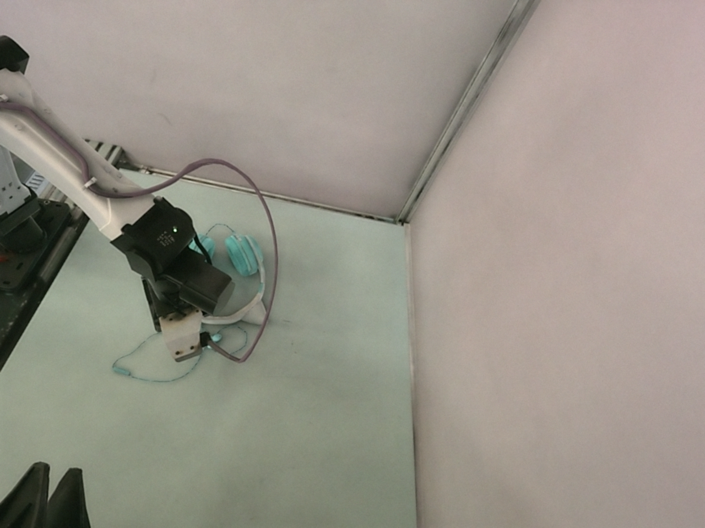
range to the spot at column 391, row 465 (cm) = 65.5
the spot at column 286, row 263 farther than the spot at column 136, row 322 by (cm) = 14.8
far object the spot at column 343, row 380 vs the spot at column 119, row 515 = spot at column 343, row 380
